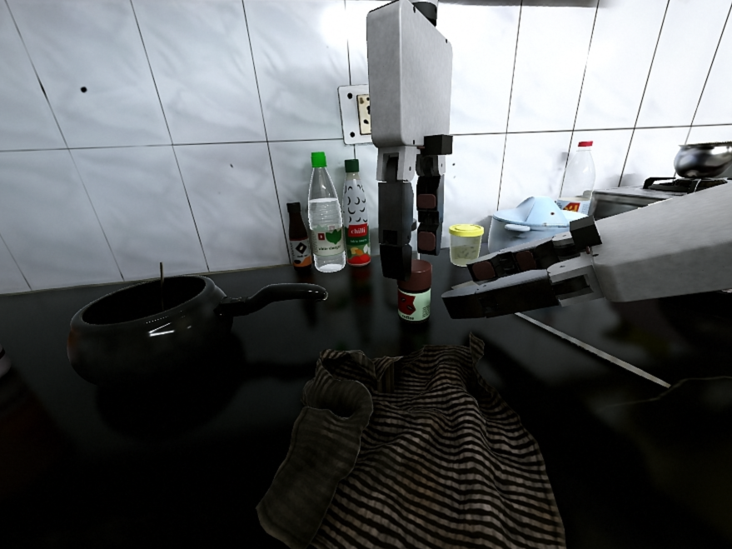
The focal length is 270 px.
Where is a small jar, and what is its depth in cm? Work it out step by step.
Pixel: (418, 315)
Edges: (398, 305), (430, 305)
Apparent size = 430 - 398 = 32 px
Real size ≈ 5.1 cm
Distance from the camera = focal length * real size / apparent size = 270 * 5.1 / 32 = 43.0 cm
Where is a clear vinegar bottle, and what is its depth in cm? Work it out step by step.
Pixel: (321, 182)
Edges: (318, 167), (332, 271)
Apparent size = sqrt((332 - 318)^2 + (271 - 167)^2) = 105 px
Real size ≈ 23.9 cm
Distance from the camera = focal length * real size / apparent size = 270 * 23.9 / 105 = 61.5 cm
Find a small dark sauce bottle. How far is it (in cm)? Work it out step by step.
Pixel: (302, 242)
Edges: (294, 212), (303, 271)
Apparent size = sqrt((303 - 294)^2 + (271 - 212)^2) = 60 px
Real size ≈ 14.5 cm
Distance from the camera = focal length * real size / apparent size = 270 * 14.5 / 60 = 65.2 cm
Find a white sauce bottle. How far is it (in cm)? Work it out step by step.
Pixel: (361, 232)
Edges: (352, 172), (359, 266)
Apparent size = sqrt((359 - 352)^2 + (266 - 172)^2) = 94 px
Real size ≈ 22.6 cm
Distance from the camera = focal length * real size / apparent size = 270 * 22.6 / 94 = 64.9 cm
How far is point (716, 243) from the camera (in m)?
0.198
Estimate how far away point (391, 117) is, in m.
0.280
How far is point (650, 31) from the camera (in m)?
0.673
